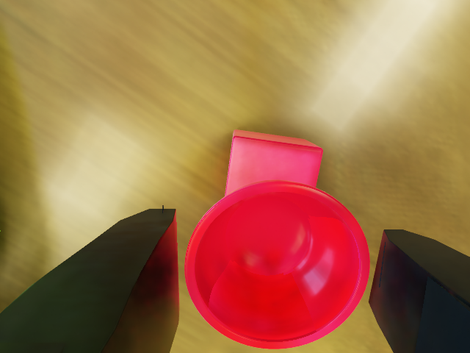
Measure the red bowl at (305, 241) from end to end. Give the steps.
Physical span ≈ 4.7 cm
Opposite edges: (213, 328), (339, 202)
Apparent span = √((339 - 213)² + (328 - 202)²) = 178 px
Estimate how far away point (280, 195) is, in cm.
9.2
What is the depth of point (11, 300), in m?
0.141
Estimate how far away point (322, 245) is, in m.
0.093
